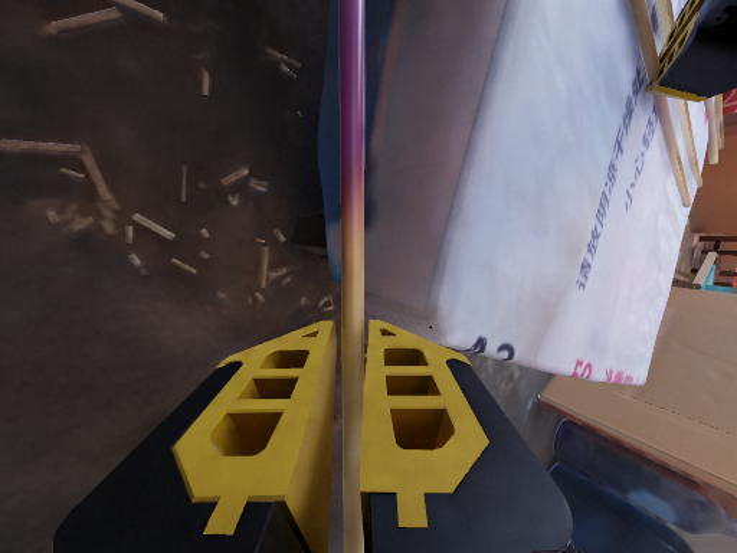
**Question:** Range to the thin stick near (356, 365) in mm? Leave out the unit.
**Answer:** 94

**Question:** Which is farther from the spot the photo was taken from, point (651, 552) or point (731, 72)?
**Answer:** point (651, 552)

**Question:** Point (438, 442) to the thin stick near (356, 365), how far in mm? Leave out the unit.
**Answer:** 42

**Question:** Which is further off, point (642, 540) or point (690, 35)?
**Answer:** point (642, 540)

